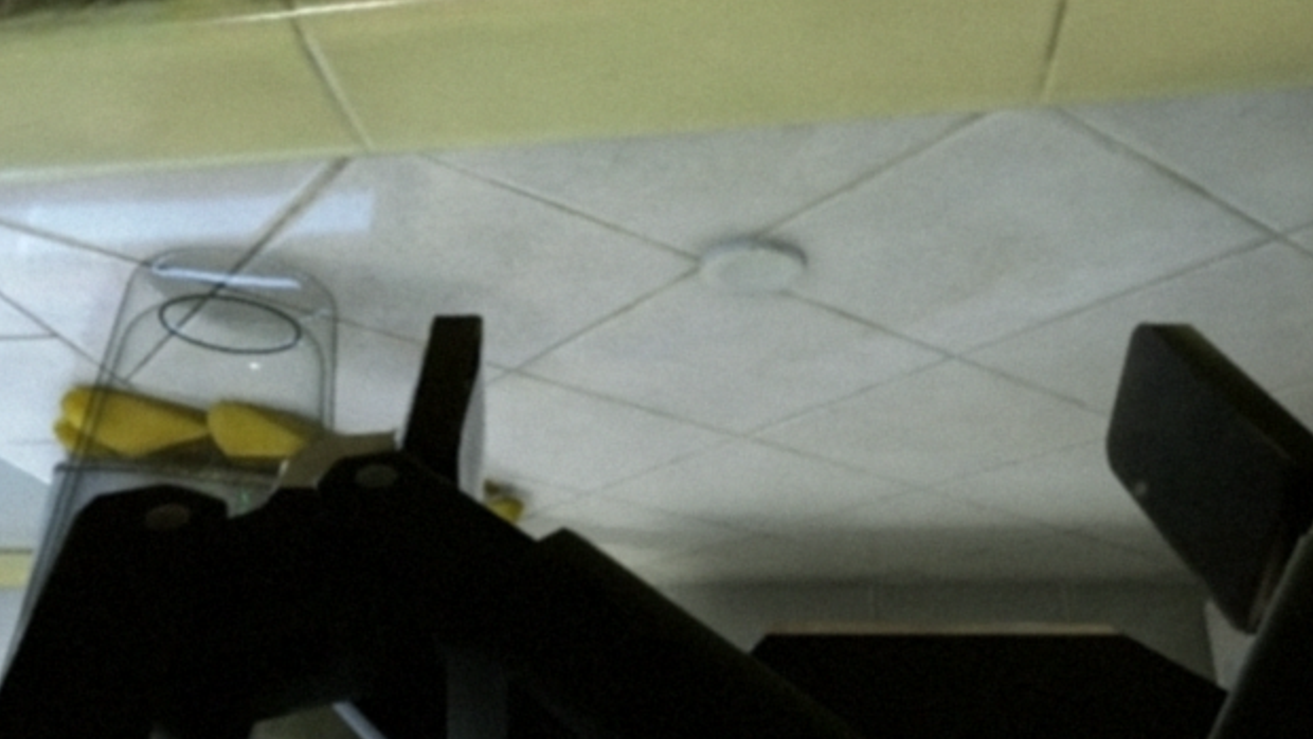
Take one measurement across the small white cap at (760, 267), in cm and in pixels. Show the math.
Physical span ≈ 2.9 cm
Edges: (698, 267), (802, 267)
Span in pixels = 802 − 698 = 104 px
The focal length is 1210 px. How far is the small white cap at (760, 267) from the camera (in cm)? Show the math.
Depth = focal length × physical span ÷ span in pixels = 1210 × 2.9 ÷ 104 = 33.7 cm
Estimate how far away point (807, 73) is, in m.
0.26
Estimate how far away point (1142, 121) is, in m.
0.28
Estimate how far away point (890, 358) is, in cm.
41.3
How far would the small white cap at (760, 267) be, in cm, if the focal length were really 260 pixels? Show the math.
Depth = focal length × physical span ÷ span in pixels = 260 × 2.9 ÷ 104 = 7.2 cm
